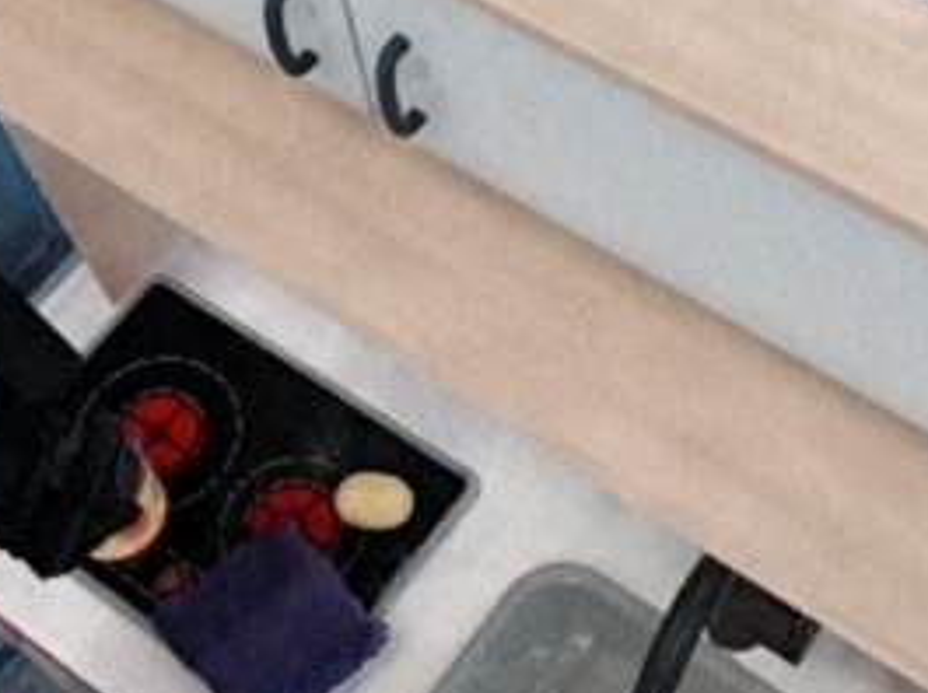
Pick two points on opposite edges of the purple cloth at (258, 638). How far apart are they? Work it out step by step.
True size ≈ 9.9 cm
Edge pixels: (204, 682), (339, 574)
Size in the image = √((339 − 204)² + (682 − 574)²) = 173 px
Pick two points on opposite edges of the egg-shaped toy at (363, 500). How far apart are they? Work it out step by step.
True size ≈ 4.5 cm
Edge pixels: (337, 500), (413, 500)
Size in the image = 413 − 337 = 76 px
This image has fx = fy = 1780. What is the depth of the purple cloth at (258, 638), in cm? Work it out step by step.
Distance from the camera = focal length × true size ÷ size in the image = 1780 × 9.9 ÷ 173 = 101.9 cm
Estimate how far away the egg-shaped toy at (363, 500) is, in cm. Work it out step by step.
Distance from the camera = focal length × true size ÷ size in the image = 1780 × 4.5 ÷ 76 = 105.4 cm
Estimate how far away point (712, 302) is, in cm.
63.0
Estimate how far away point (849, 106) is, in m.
0.520
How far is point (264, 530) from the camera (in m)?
1.073
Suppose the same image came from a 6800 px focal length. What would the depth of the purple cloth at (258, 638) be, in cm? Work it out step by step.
Distance from the camera = focal length × true size ÷ size in the image = 6800 × 9.9 ÷ 173 = 389.1 cm
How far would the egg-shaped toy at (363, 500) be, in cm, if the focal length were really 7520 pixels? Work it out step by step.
Distance from the camera = focal length × true size ÷ size in the image = 7520 × 4.5 ÷ 76 = 445.3 cm
